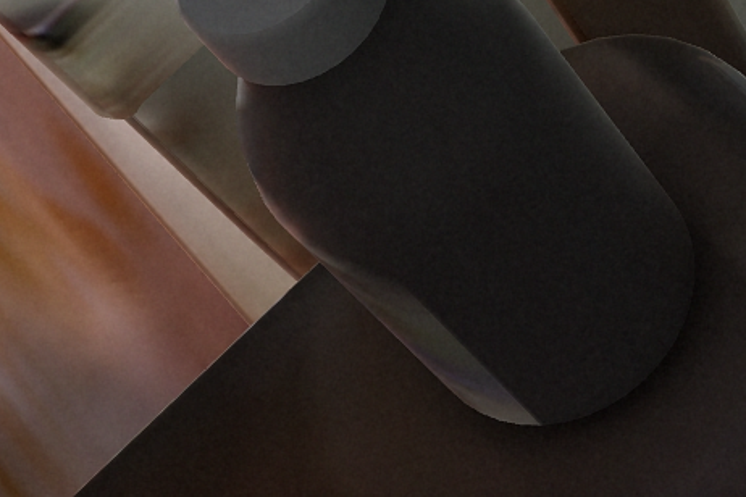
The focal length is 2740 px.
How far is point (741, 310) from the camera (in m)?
0.569
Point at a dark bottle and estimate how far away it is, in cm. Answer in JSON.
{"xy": [585, 283], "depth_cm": 53.3}
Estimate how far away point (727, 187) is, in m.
0.585
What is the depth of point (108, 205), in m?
1.226
